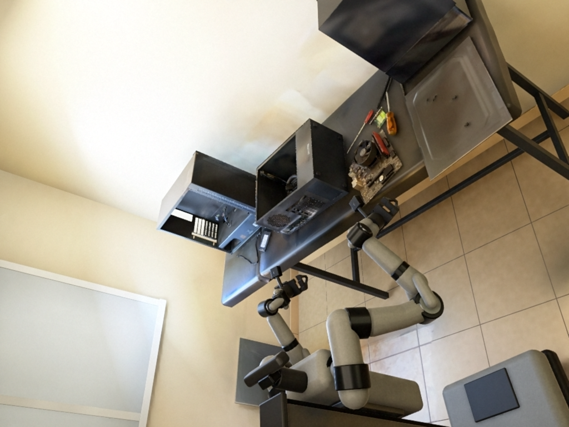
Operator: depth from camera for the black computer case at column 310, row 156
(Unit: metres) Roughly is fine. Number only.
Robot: 1.9
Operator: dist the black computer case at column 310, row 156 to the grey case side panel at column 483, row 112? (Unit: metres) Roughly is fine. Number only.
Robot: 0.7
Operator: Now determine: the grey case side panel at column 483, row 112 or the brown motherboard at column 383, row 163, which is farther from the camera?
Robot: brown motherboard
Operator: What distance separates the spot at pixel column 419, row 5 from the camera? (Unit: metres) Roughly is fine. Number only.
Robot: 1.6
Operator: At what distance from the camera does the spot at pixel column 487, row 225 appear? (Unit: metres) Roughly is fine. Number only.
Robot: 2.4
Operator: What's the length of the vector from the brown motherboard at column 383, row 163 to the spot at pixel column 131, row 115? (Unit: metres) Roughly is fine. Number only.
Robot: 1.3
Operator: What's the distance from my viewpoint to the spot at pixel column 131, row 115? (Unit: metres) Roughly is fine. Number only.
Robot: 2.4
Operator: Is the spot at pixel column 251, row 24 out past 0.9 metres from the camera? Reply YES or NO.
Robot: YES
